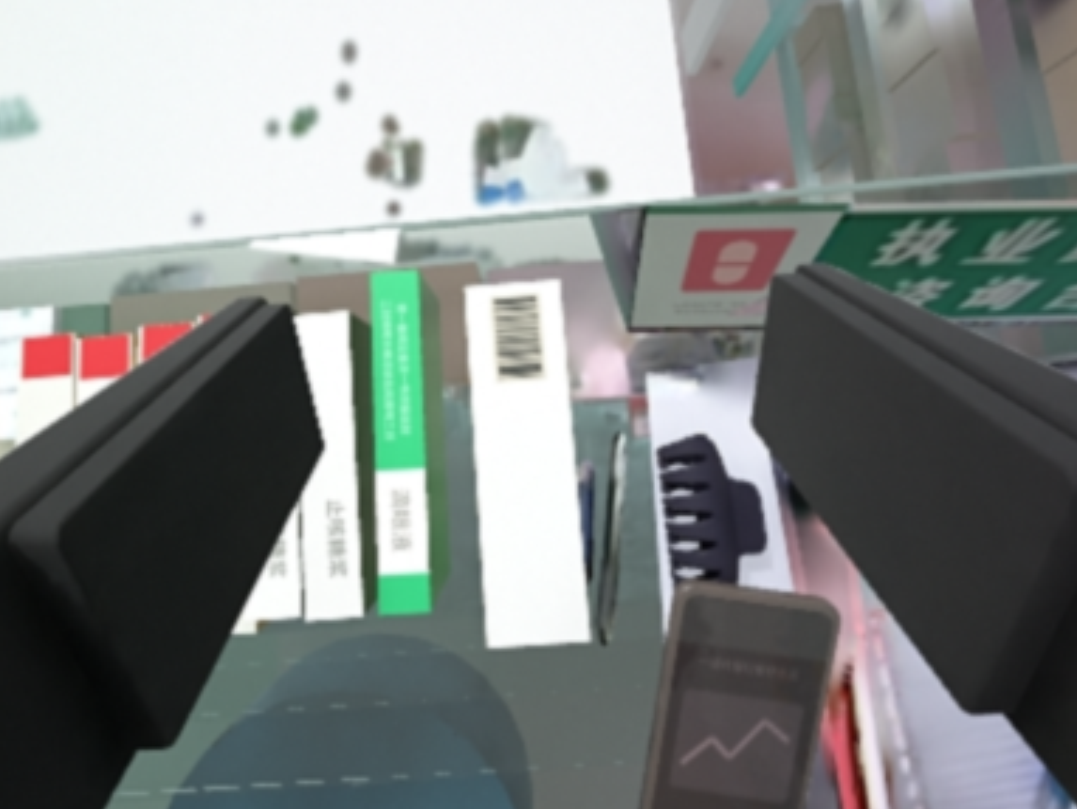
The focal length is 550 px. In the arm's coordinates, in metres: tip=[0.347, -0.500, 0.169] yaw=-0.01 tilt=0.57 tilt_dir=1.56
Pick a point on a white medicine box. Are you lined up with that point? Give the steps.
White medicine box: at (537, 432)
Spot straight below the gripper: (527, 403)
Gap right in the image ≈ 0.003 m
Gap up in the image ≈ -0.011 m
Image right, in the arm's axes = (cos(yaw), sin(yaw)) = (cos(-0.01), sin(-0.01)) = (1.000, -0.010)
Image up, in the arm's axes = (-sin(yaw), cos(yaw)) = (0.010, 1.000)
Move = gap right × image right + gap up × image up = 0.003 × (1.000, -0.010) + (-0.011) × (0.010, 1.000) = (0.003, -0.011) m
New position = tip + move = (0.347, -0.500) + (0.003, -0.011) = (0.350, -0.511) m
Distance to move = √(0.003² + (-0.011)²) = 0.011 m
Lined up (within 0.02 m)? 0.011 < 0.02, so yes
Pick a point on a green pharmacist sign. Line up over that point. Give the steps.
Green pharmacist sign: at (680, 294)
Spot straight below the gripper: (527, 403)
Gap right in the image ≈ 0.079 m
Gap up in the image ≈ 0.052 m
Image right, in the arm's axes = (cos(yaw), sin(yaw)) = (cos(-0.01), sin(-0.01)) = (1.000, -0.010)
Image up, in the arm's axes = (-sin(yaw), cos(yaw)) = (0.010, 1.000)
Move = gap right × image right + gap up × image up = 0.079 × (1.000, -0.010) + 0.052 × (0.010, 1.000) = (0.080, 0.051) m
New position = tip + move = (0.347, -0.500) + (0.080, 0.051) = (0.427, -0.449) m
Distance to move = √(0.080² + 0.051²) = 0.095 m
Lined up already (within 0.02 m)? 0.095 ≥ 0.02, so no
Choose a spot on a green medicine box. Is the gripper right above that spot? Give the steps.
Green medicine box: at (418, 559)
Spot straight below the gripper: (527, 403)
Gap right in the image ≈ -0.049 m
Gap up in the image ≈ -0.061 m
Image right, in the arm's axes = (cos(yaw), sin(yaw)) = (cos(-0.01), sin(-0.01)) = (1.000, -0.010)
Image up, in the arm's axes = (-sin(yaw), cos(yaw)) = (0.010, 1.000)
Move = gap right × image right + gap up × image up = -0.049 × (1.000, -0.010) + (-0.061) × (0.010, 1.000) = (-0.050, -0.061) m
New position = tip + move = (0.347, -0.500) + (-0.050, -0.061) = (0.297, -0.561) m
Distance to move = √((-0.050)² + (-0.061)²) = 0.079 m
Lined up (within 0.02 m)? 0.079 ≥ 0.02, so no
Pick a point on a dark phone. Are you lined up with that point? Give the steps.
Dark phone: at (771, 703)
Spot straight below the gripper: (527, 403)
Gap right in the image ≈ 0.103 m
Gap up in the image ≈ -0.139 m
Image right, in the arm's axes = (cos(yaw), sin(yaw)) = (cos(-0.01), sin(-0.01)) = (1.000, -0.010)
Image up, in the arm's axes = (-sin(yaw), cos(yaw)) = (0.010, 1.000)
Move = gap right × image right + gap up × image up = 0.103 × (1.000, -0.010) + (-0.139) × (0.010, 1.000) = (0.102, -0.140) m
New position = tip + move = (0.347, -0.500) + (0.102, -0.140) = (0.449, -0.640) m
Distance to move = √(0.102² + (-0.140)²) = 0.173 m
Lined up (within 0.02 m)? 0.173 ≥ 0.02, so no
